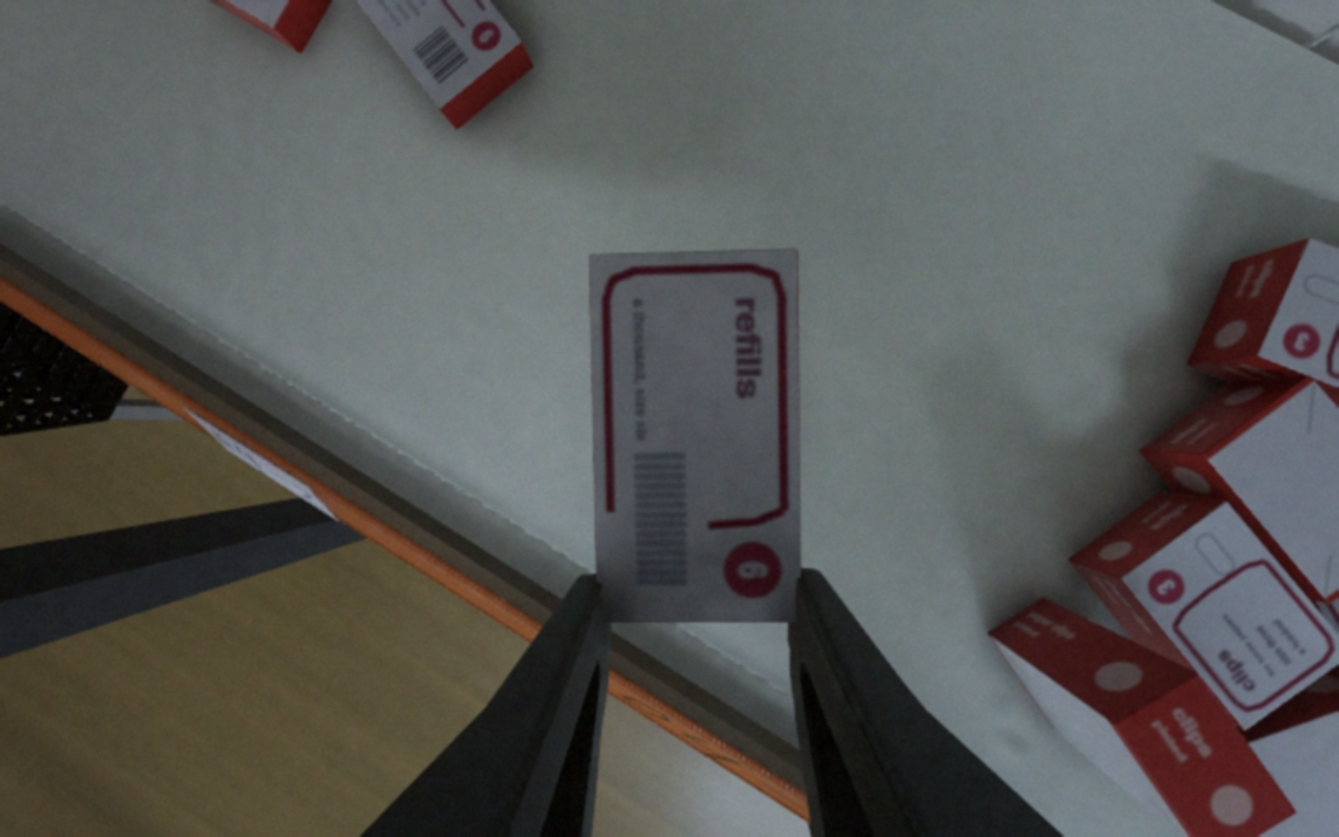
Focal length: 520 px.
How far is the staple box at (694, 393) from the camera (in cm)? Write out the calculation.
True size ≈ 6.5 cm
Endpoints: (693, 251), (698, 622)
Apparent size = sqrt((698 - 693)^2 + (622 - 251)^2) = 371 px
Distance from the camera = focal length * true size / apparent size = 520 * 6.5 / 371 = 9.1 cm
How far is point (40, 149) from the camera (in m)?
0.200
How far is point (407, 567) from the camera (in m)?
1.207
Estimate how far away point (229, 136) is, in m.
0.196
